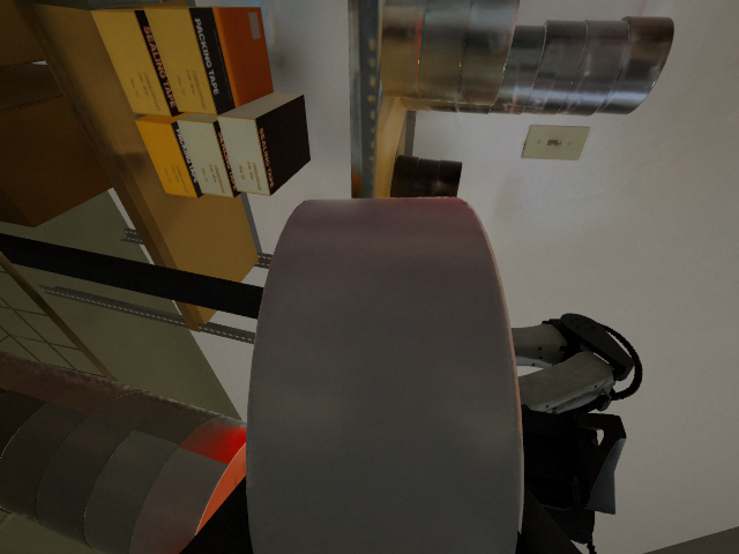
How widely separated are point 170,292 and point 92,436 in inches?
14.65

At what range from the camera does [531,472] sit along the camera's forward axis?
256mm

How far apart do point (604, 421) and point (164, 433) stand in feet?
1.15

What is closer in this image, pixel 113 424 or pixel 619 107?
pixel 113 424

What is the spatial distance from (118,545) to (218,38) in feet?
2.30

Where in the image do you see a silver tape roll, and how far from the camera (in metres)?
(352, 420), 0.060 metres

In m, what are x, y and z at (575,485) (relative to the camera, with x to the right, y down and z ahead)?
(0.201, 0.203, 0.312)

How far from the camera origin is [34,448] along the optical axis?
11.02 inches

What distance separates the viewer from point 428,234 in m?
0.08

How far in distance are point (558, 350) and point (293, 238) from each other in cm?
54.8

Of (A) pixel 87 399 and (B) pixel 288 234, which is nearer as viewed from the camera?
(B) pixel 288 234

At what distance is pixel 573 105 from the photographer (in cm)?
51.3

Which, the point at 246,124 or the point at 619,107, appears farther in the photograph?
the point at 246,124

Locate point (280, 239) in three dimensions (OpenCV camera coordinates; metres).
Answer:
(-0.022, -0.009, 0.079)

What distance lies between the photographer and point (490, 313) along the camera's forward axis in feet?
0.21

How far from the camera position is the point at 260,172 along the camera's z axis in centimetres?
65.0

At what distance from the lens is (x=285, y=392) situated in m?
0.06

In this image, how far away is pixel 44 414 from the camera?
0.978 feet
